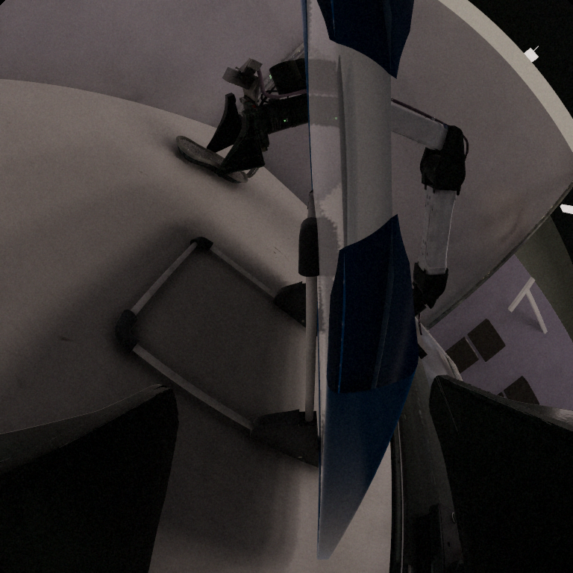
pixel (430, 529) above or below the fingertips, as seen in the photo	below
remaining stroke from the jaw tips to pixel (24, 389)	0.8 cm
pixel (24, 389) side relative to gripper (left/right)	left
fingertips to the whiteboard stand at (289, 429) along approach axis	7.7 cm
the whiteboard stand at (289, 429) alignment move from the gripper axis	left: 0.4 cm, down: 2.4 cm
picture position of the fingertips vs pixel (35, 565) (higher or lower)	higher
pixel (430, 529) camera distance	16.4 cm
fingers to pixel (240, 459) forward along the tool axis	7.3 cm
